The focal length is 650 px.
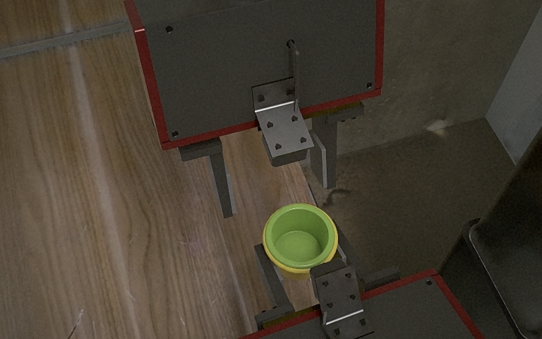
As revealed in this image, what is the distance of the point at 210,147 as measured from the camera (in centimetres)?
41.5

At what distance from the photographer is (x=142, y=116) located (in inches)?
30.16

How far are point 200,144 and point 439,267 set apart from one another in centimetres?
56.8

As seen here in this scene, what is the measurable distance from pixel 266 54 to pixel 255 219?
33.8 centimetres

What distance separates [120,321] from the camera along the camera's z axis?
63.9cm

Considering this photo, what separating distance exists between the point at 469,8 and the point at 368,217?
0.572 metres

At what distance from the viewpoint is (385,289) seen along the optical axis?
0.438m

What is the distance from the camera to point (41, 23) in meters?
0.838

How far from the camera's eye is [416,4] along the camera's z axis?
4.395 ft

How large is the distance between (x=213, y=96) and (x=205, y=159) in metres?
0.351

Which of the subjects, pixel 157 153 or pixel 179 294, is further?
pixel 157 153

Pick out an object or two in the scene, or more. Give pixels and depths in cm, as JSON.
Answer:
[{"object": "small green yellow cup", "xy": [301, 241], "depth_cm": 50.7}, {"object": "small yellow green container", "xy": [287, 274], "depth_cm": 48.8}]

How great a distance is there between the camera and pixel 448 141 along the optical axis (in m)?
1.799

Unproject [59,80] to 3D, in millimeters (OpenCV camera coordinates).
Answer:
(-258, -108, 791)

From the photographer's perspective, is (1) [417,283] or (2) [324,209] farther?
(2) [324,209]

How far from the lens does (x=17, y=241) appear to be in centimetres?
68.1

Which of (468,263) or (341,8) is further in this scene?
(468,263)

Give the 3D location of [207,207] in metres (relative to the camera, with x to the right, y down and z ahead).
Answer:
(-0.070, 0.042, 0.706)
